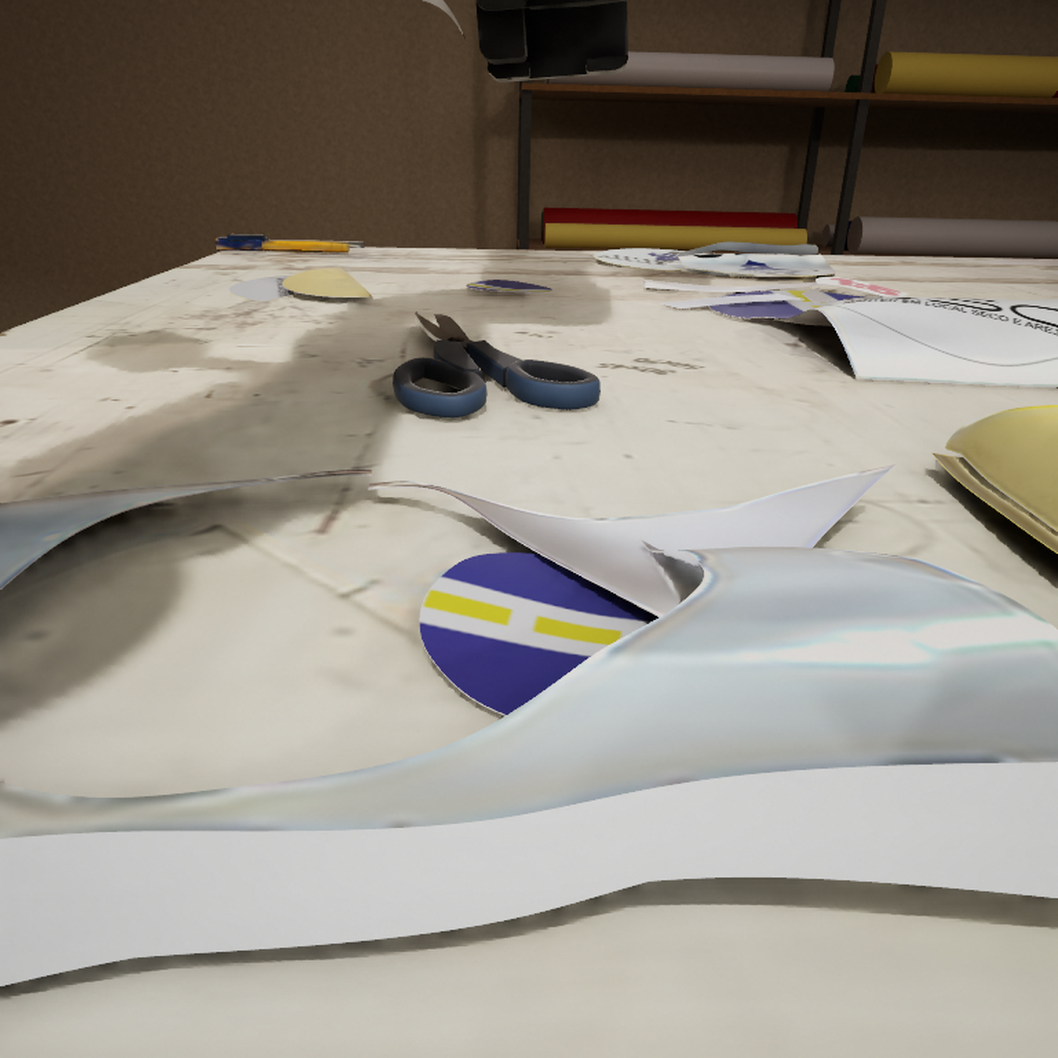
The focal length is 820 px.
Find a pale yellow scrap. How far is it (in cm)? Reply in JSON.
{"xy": [335, 281], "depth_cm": 50.1}
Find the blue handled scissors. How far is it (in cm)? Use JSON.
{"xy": [459, 357], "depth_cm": 29.6}
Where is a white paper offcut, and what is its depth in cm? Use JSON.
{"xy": [759, 721], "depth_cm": 8.3}
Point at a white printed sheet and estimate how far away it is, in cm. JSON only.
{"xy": [1031, 347], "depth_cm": 32.1}
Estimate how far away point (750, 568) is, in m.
0.122
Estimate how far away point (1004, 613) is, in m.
0.099
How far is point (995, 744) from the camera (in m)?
0.080
